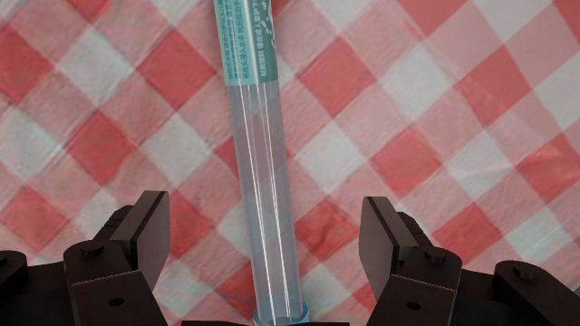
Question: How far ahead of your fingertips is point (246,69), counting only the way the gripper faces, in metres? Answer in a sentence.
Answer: In the pointing direction, the distance still to close between the jaws and point (246,69) is 0.088 metres.

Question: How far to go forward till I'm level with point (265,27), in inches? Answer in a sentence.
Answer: Counting only the direction the gripper points, point (265,27) is ahead of the jaw tips by 3.6 inches.

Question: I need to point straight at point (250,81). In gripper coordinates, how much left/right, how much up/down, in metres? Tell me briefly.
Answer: You'd move 0.007 metres to the left and 0.033 metres up.

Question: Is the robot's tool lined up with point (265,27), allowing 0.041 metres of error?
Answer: No.

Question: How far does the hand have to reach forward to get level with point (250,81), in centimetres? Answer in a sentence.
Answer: Ignoring sideways offset, point (250,81) is ahead of the fingertips along the gripper's axis by 8.8 centimetres.

